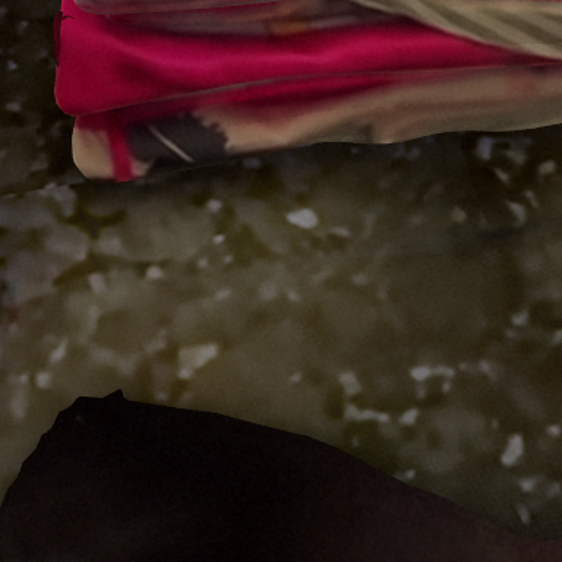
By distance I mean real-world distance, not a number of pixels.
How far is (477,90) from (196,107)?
100mm

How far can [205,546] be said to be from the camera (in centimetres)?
27.1

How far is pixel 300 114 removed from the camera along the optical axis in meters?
0.314

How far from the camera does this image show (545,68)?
0.320 meters

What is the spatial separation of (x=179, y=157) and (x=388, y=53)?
0.264ft

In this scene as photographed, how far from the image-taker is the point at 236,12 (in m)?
0.305

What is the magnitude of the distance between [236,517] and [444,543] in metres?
0.066

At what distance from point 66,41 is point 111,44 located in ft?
0.053

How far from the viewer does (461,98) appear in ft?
1.048

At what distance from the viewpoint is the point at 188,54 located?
11.64 inches

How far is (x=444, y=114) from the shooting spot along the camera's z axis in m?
0.323

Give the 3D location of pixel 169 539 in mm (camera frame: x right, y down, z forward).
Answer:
(-34, 78, 273)

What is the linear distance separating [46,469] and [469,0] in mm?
210

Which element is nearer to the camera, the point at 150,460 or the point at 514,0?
the point at 150,460

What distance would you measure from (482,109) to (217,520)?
17.0 cm

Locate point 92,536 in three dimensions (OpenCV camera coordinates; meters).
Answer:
(-0.057, 0.077, 0.275)

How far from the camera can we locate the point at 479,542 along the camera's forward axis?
0.282 metres

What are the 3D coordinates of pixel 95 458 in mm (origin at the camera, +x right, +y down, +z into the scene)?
(-58, 56, 286)

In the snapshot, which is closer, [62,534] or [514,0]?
[62,534]

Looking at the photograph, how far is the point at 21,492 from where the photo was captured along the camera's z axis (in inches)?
11.31
